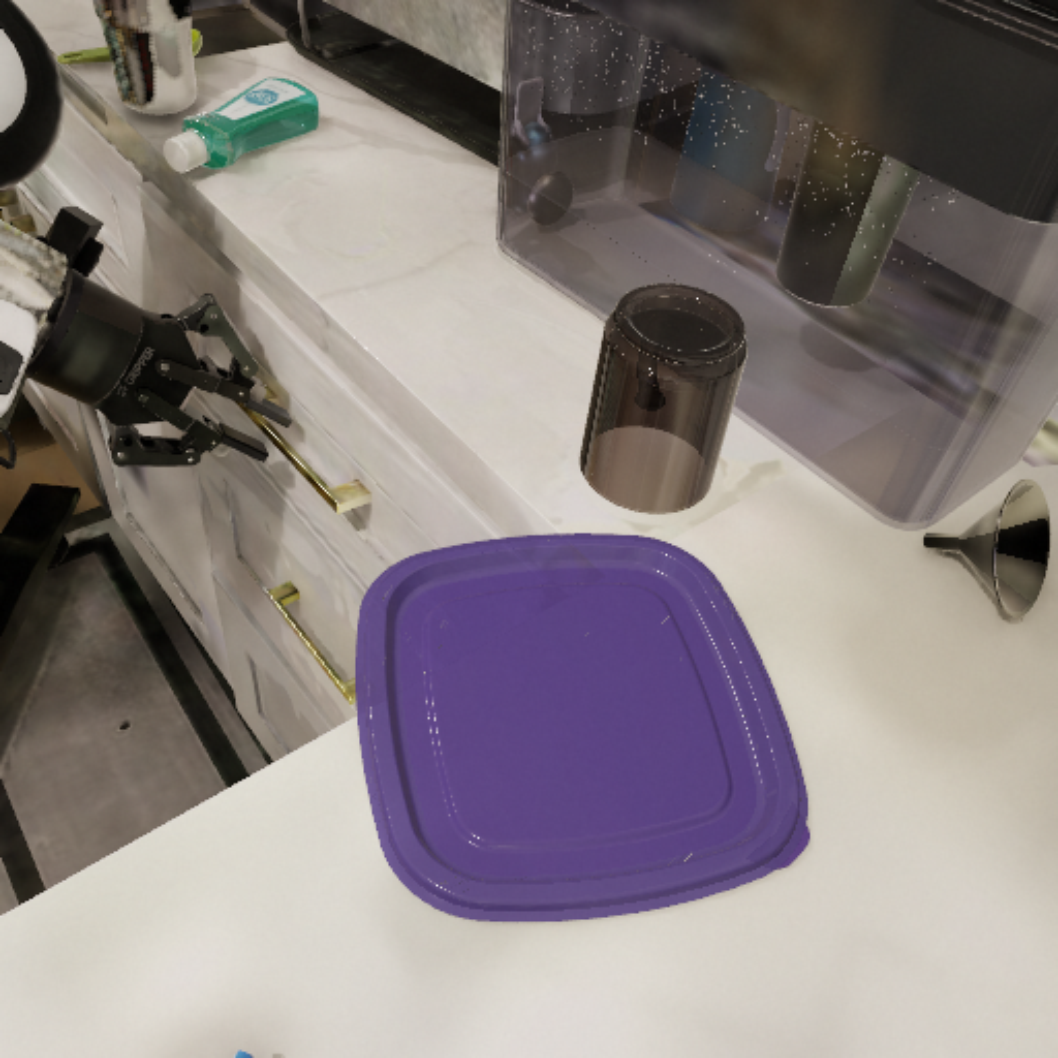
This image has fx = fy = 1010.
**which is deeper the purple lid or the silver metal cup**
The silver metal cup

**open gripper how much for the dark translucent cylindrical container at (676, 337) in cm?**
6.8 cm

**How long is the dark translucent cylindrical container at (676, 337), measured along its longest visible side in cm?**
11.4 cm

**The green bottle at (284, 120) or the steel funnel, farther from camera?**
The green bottle

